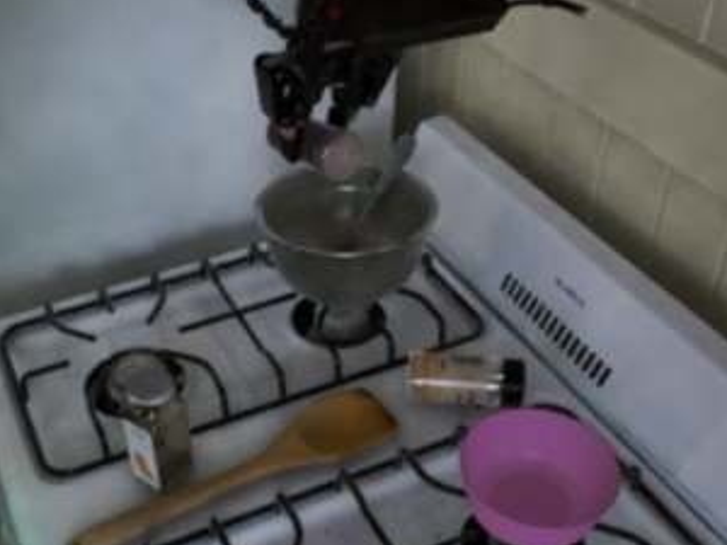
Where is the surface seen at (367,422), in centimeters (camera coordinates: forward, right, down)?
(83.7, 0.2, 13.4)

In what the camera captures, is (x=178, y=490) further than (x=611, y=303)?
No

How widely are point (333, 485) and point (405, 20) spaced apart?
378 mm

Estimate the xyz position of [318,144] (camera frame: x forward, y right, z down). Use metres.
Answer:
(0.821, -0.040, -0.109)

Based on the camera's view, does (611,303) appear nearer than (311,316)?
Yes

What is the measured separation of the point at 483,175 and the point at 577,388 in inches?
9.81

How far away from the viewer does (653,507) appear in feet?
2.626

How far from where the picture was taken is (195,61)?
1.008 metres

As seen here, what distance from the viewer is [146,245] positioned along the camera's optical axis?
110.4 centimetres

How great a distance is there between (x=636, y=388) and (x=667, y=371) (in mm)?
34

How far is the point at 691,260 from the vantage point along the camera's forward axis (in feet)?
2.962

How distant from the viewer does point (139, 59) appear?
0.976 meters

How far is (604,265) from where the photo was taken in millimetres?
883

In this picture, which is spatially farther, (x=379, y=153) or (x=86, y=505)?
(x=379, y=153)

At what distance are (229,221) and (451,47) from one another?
335 millimetres

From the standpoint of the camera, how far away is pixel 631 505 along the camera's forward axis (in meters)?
0.812

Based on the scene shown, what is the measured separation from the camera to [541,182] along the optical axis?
3.541 feet
